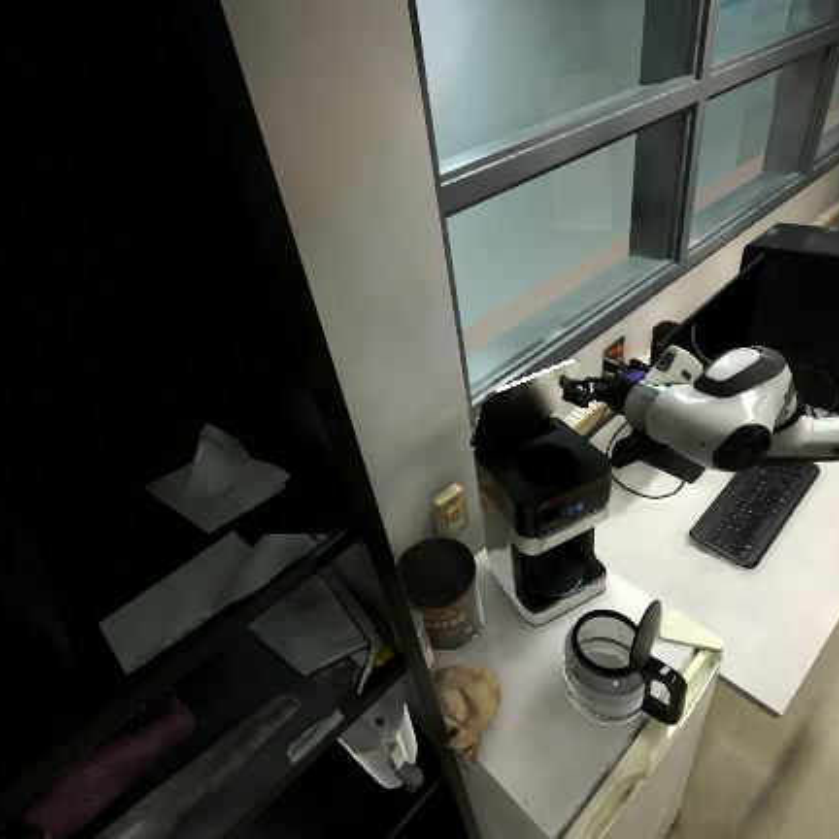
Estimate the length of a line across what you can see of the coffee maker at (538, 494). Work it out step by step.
Actual span ≈ 26.2 cm
Opposite edges: (480, 503), (611, 484)
Span in pixels = sqrt((611 - 480)^2 + (503 - 484)^2) = 132 px
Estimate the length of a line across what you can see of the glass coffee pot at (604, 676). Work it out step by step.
Actual span ≈ 17.5 cm
Opposite edges: (563, 679), (664, 662)
Span in pixels = sqrt((664 - 563)^2 + (679 - 662)^2) = 102 px
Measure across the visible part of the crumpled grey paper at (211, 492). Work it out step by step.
Actual span ≈ 12.2 cm
Opposite edges: (191, 522), (243, 446)
Span in pixels = sqrt((243 - 191)^2 + (522 - 446)^2) = 92 px
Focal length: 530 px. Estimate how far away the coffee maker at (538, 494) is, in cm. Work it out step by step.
Depth = focal length * actual span / span in pixels = 530 * 26.2 / 132 = 105.2 cm
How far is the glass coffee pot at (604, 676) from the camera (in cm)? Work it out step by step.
Depth = focal length * actual span / span in pixels = 530 * 17.5 / 102 = 90.9 cm
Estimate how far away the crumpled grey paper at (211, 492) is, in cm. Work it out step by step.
Depth = focal length * actual span / span in pixels = 530 * 12.2 / 92 = 70.3 cm
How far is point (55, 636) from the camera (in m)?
0.49
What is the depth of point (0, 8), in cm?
47.0
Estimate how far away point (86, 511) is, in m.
0.68
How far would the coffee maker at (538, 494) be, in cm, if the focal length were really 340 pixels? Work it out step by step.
Depth = focal length * actual span / span in pixels = 340 * 26.2 / 132 = 67.5 cm
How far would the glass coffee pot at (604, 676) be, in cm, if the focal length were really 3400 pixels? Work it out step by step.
Depth = focal length * actual span / span in pixels = 3400 * 17.5 / 102 = 583.3 cm
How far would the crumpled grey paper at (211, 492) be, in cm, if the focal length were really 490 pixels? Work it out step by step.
Depth = focal length * actual span / span in pixels = 490 * 12.2 / 92 = 65.0 cm
